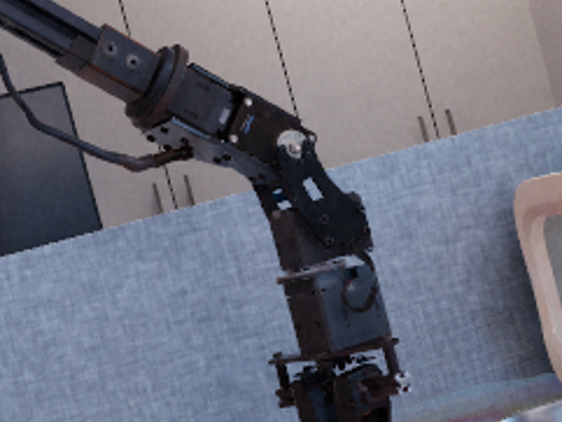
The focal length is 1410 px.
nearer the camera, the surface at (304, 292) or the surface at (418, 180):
surface at (304, 292)
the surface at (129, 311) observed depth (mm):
995
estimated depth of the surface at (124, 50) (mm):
707
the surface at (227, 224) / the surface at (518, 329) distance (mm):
220
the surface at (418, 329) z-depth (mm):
1001
